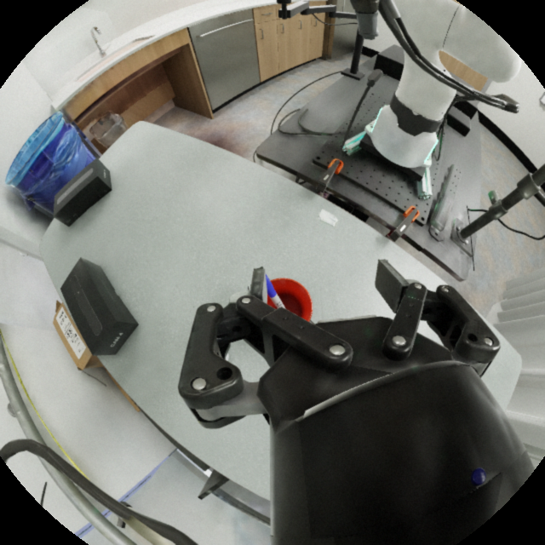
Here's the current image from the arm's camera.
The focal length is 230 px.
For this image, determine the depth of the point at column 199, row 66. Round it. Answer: 109 cm
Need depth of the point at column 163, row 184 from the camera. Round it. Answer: 51 cm
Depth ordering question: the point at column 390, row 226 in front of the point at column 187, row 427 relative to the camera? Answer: No
